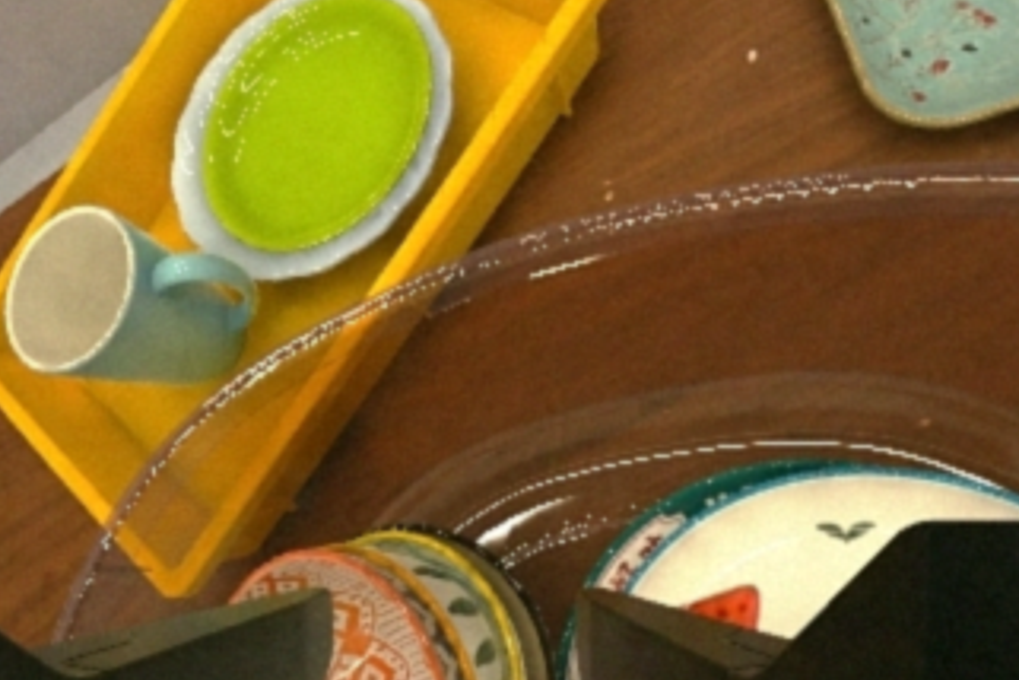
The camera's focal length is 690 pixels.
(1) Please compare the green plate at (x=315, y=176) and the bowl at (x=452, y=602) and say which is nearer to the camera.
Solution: the bowl
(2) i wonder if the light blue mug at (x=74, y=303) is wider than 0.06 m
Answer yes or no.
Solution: yes
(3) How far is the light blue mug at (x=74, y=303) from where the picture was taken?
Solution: ~0.380 m
